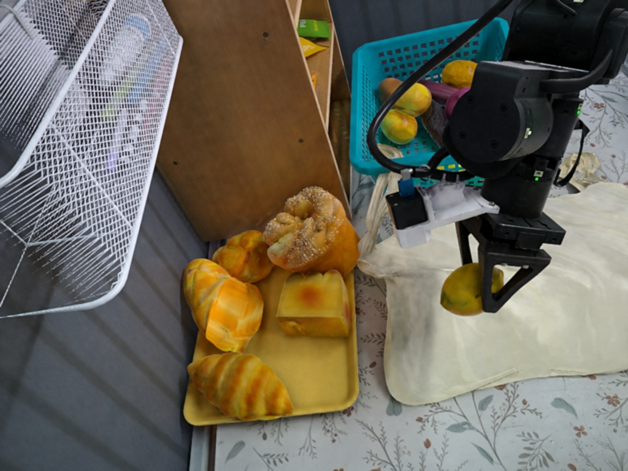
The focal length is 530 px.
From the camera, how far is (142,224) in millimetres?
689

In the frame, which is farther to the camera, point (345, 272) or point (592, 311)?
point (345, 272)

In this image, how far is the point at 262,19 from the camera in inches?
23.27

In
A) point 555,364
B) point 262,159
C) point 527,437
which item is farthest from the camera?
point 262,159

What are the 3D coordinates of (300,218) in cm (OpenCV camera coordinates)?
(-1.8, -2.3, 72.4)

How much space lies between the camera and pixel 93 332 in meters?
0.525

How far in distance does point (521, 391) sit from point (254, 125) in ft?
1.499

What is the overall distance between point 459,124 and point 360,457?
14.72 inches

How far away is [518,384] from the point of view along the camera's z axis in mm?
582

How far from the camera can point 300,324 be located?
67.3 cm

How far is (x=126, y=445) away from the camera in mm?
533

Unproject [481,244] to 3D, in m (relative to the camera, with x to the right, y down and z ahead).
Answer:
(0.148, 0.008, 0.465)

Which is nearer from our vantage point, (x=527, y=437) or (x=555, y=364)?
(x=527, y=437)

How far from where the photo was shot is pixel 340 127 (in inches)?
37.95

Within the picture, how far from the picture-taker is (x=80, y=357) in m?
0.495

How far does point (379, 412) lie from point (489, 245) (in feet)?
0.842

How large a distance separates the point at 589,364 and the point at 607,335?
1.55 inches
